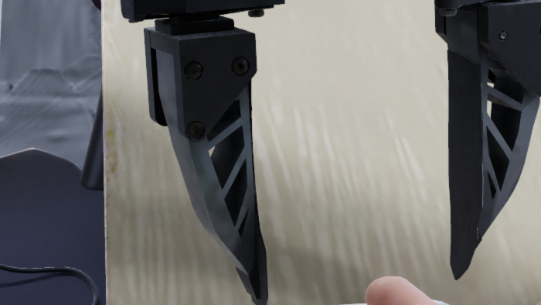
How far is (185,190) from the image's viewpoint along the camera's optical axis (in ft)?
1.999

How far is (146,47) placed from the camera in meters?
0.509

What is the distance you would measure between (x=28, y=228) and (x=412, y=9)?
0.508 metres

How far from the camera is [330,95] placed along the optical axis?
0.681 m

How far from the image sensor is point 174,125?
0.500 meters

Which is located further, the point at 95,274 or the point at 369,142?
the point at 95,274

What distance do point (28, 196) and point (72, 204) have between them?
1.44 inches

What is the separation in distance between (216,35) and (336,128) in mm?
185

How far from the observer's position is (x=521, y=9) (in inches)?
20.19

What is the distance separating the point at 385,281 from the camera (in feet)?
1.456

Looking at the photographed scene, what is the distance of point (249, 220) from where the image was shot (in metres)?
0.502

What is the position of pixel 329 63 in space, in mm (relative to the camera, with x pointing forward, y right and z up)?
(707, 27, 40)

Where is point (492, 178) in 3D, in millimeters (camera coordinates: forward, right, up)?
(530, 75, -9)

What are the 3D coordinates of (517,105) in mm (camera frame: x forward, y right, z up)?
(527, 83, 16)

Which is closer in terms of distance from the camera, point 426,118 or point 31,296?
point 426,118

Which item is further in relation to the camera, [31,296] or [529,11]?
[31,296]

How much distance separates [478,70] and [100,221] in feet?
2.329

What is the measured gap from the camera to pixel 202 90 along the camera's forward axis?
0.479m

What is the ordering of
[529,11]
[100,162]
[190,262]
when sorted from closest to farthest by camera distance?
[529,11] < [190,262] < [100,162]

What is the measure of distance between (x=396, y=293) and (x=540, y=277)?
143 millimetres

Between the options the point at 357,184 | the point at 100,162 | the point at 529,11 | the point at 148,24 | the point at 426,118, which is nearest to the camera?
the point at 529,11

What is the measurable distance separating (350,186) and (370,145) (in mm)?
34

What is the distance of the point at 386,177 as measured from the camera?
2.049ft
